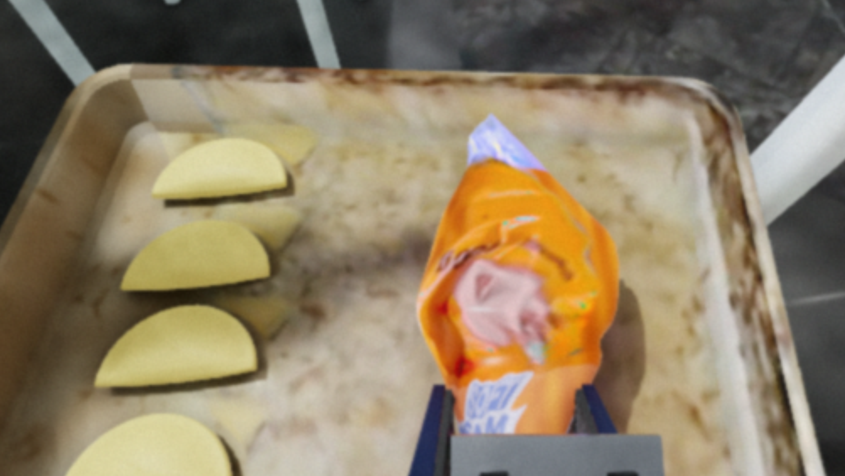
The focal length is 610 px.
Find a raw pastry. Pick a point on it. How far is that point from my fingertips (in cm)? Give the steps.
Where the fingertips would meet: pixel (513, 427), depth ≈ 18.6 cm
Raw pastry: pixel (188, 465), depth ≈ 20.9 cm
Forward = object depth - fingertip depth = 20.9 - 18.6 = 2.3 cm
Right of the fingertips ≈ -10.9 cm
Down from the fingertips ≈ 2.2 cm
Straight-line distance = √(forward² + right² + down²) = √(2.3² + (-10.9)² + 2.2²) = 11.4 cm
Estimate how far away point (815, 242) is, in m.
0.745
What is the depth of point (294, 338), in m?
0.245
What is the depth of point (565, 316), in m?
0.189
